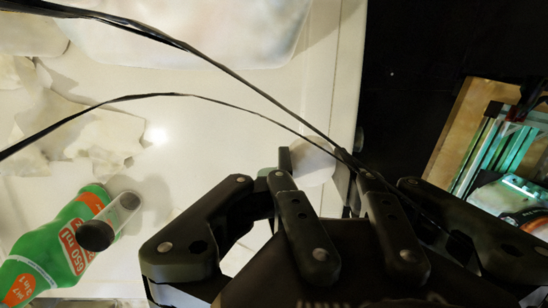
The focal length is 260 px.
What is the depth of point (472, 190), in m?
0.68
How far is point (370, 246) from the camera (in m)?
0.09
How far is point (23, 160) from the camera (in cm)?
37.9
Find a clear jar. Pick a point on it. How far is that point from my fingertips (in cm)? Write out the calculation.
Where the fingertips would meet: at (309, 159), depth: about 17.2 cm
Clear jar: at (114, 214), depth: about 39.4 cm
Ahead = object depth - fingertip depth = 39.4 - 17.2 = 22.2 cm
Right of the fingertips: about -26.9 cm
Down from the fingertips: about 8.9 cm
Total distance = sqrt(ahead^2 + right^2 + down^2) = sqrt(22.2^2 + (-26.9)^2 + 8.9^2) = 36.0 cm
